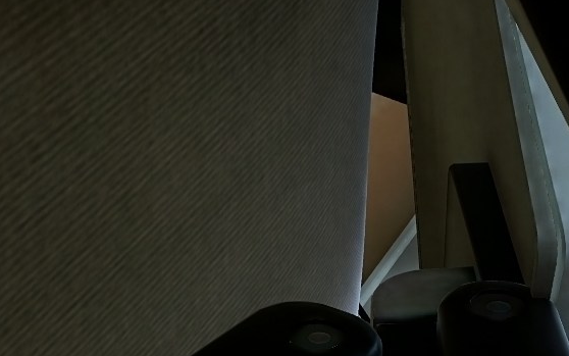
Work out how much farther the spot at pixel <201, 217> lies from the camera than the spot at pixel <21, 46> does.
A. 6 cm
B. 19 cm
C. 3 cm
D. 10 cm
D.
I need to know: is the spot at pixel <2, 233> over 70 cm from the camera?
A. Yes
B. No
B.
Q: distance between the spot at pixel <2, 233> and the spot at pixel <527, 1>?
A. 41 cm
B. 25 cm
B.
Tell me how far into the scene the spot at pixel <222, 229> sits, measured from the camera.
A. 6 cm
B. 11 cm
C. 21 cm
D. 39 cm
D.
What distance separates the spot at pixel <424, 297> from the camera?
A. 21 cm
B. 32 cm
C. 9 cm
D. 14 cm
D.
